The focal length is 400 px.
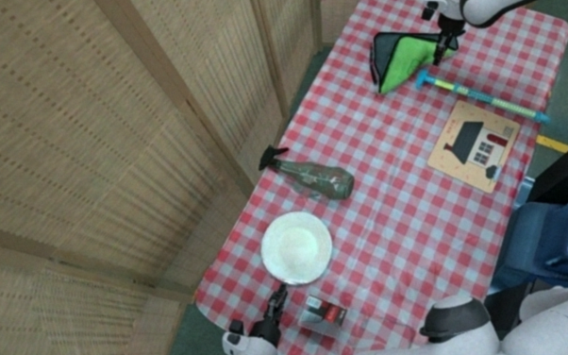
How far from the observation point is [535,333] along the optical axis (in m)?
0.59

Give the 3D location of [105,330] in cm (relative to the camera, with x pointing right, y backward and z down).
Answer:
(-56.0, -132.1, 48.3)

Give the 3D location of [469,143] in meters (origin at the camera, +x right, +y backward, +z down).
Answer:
(0.573, -1.202, -0.103)

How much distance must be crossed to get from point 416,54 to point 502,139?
15.70 inches

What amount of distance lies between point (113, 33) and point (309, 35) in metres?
1.40

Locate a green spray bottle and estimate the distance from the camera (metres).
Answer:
[312, 179], 1.150 metres

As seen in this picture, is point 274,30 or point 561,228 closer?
point 561,228

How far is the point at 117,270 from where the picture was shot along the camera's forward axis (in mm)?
1298

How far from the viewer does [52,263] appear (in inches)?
41.62

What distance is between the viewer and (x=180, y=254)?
159.1cm

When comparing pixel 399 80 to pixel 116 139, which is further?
pixel 399 80

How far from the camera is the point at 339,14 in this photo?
2.02m

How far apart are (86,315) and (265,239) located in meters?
0.57

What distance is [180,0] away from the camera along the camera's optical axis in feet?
3.33

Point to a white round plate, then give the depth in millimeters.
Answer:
[286,244], 1164 millimeters

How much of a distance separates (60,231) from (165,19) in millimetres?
576

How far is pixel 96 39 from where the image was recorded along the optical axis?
827mm

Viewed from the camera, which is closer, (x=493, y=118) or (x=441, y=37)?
(x=441, y=37)

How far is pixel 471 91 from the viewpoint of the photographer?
1241mm
